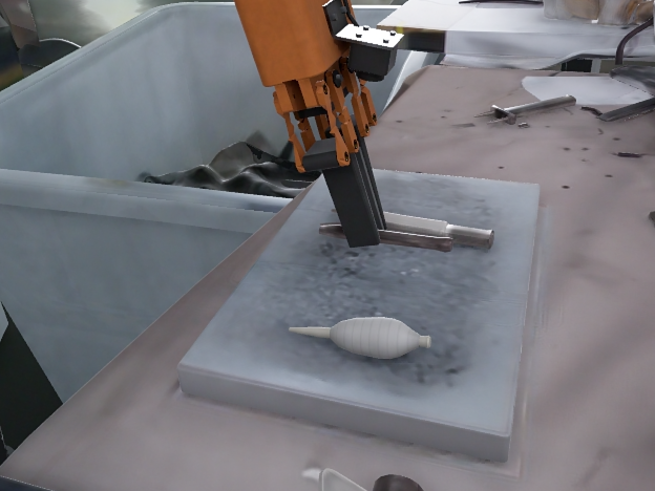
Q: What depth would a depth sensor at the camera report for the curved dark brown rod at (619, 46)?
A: The curved dark brown rod at (619, 46) has a depth from the camera of 870 mm.
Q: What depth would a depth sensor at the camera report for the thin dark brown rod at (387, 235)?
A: The thin dark brown rod at (387, 235) has a depth from the camera of 450 mm.
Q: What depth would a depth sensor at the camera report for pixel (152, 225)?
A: Pixel (152, 225) has a depth from the camera of 945 mm.
